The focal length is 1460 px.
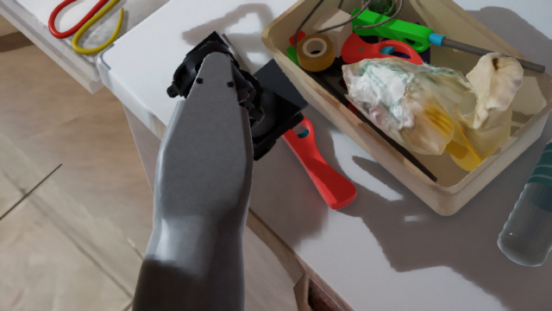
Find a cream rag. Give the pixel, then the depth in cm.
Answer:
[498, 78], 155.1 cm

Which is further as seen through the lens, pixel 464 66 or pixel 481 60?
pixel 464 66

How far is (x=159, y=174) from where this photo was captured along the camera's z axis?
4.470ft

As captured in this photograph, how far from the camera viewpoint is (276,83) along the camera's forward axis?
1.566 meters

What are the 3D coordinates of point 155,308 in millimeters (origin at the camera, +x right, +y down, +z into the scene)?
(-107, 136, 1303)

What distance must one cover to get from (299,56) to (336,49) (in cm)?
6.3

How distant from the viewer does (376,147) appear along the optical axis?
64.17 inches

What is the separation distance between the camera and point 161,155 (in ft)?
4.492

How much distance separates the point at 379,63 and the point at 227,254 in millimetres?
372

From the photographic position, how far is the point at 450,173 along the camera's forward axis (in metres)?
1.657

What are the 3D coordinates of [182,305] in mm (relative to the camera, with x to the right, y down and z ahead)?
(-83, 133, 1298)

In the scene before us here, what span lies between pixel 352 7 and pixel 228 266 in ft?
1.746

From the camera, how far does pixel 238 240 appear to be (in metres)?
1.360

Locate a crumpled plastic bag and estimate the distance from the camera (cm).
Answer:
(404, 104), 155.7 cm

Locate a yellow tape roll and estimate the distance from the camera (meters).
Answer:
[304, 55], 1.667 meters

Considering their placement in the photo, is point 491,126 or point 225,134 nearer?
point 225,134

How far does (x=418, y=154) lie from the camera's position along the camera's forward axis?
5.490 feet

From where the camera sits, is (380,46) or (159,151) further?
(380,46)

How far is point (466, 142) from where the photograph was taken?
1.607 meters

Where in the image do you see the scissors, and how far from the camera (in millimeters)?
[84,28], 1858 millimeters

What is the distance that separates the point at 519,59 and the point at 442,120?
0.121m
